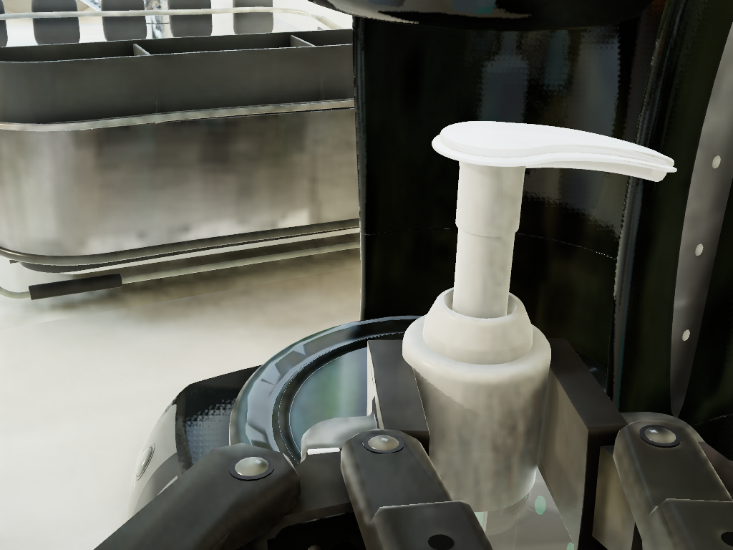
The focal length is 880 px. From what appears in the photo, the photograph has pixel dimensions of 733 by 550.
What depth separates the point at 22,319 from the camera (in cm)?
51.6

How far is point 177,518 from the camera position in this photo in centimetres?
10.4

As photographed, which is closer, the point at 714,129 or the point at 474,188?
the point at 474,188

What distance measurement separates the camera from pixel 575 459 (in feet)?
0.455

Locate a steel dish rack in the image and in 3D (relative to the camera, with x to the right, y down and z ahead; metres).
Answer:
[203, 182], at (-0.091, -0.052, 0.489)

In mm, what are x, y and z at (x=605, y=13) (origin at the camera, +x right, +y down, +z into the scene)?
(64, -70, 235)

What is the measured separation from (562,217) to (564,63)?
67mm

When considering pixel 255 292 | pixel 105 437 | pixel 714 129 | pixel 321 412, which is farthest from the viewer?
pixel 255 292

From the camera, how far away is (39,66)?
1.414 feet

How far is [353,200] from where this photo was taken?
0.538 meters

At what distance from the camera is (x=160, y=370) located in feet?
1.544

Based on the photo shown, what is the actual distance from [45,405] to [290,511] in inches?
14.08

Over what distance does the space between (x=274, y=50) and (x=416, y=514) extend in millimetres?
414

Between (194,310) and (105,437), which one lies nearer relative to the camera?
(105,437)

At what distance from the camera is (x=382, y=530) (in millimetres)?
96

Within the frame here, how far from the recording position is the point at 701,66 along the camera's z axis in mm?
210

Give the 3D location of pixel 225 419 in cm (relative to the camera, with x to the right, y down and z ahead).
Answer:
(-5.7, 5.8, 35.1)

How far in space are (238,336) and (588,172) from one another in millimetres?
230
